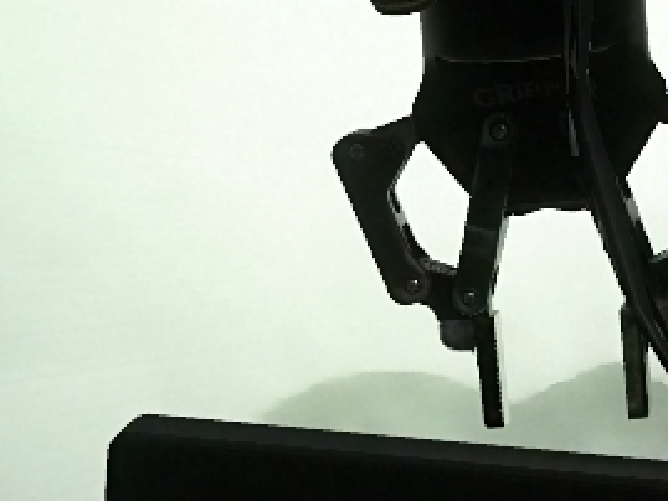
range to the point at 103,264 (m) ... 2.28
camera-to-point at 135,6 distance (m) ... 2.41
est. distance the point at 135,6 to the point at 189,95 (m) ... 0.06
